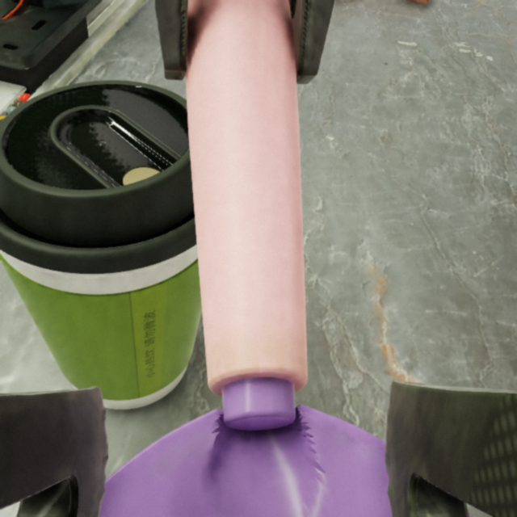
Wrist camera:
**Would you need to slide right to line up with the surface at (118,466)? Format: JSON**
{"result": false}

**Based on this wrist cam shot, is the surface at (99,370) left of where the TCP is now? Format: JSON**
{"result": true}

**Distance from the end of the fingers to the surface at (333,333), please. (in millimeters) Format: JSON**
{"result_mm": 237}

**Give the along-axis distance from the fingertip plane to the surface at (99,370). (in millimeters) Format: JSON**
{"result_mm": 154}

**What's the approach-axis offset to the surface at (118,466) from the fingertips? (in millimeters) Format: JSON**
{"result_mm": 161}

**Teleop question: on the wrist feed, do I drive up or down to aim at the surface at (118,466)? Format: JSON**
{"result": "down"}

